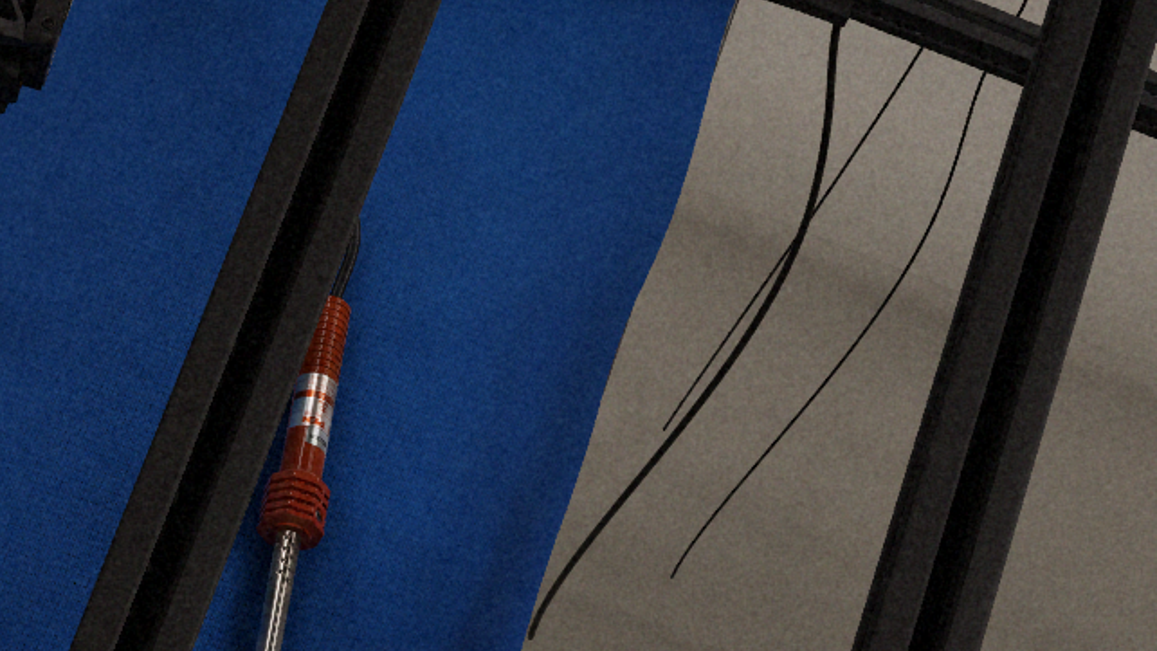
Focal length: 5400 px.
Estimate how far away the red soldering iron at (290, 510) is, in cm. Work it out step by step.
True size ≈ 2.6 cm
Edge pixels: (261, 505), (325, 518)
Size in the image = √((325 - 261)² + (518 - 505)²) = 65 px
Distance = focal length · true size / size in the image = 5400 · 2.6 / 65 = 216.0 cm
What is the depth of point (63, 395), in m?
2.143
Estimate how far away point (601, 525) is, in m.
2.825
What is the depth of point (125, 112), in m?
2.214
